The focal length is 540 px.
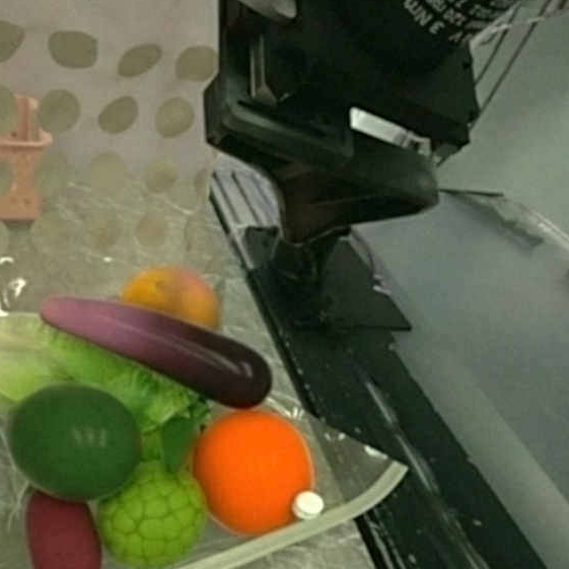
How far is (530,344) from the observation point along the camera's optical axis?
2.254 ft

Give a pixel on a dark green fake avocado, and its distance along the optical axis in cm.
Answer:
[92, 443], 25.0 cm

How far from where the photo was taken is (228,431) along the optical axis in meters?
0.31

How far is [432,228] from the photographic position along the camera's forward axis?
2.947 ft

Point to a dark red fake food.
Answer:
(55, 548)

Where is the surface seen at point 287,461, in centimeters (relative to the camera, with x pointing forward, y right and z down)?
(30.7, 0.0, 10.4)

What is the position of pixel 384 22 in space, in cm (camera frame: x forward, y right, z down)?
(19.1, 2.4, -7.2)

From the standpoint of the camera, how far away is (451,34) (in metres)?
0.20

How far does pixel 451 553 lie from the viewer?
394mm

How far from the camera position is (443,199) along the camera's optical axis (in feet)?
3.35

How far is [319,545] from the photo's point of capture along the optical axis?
363 millimetres

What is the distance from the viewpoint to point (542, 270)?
2.883 feet

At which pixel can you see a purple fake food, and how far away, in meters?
(234, 361), 0.330 meters
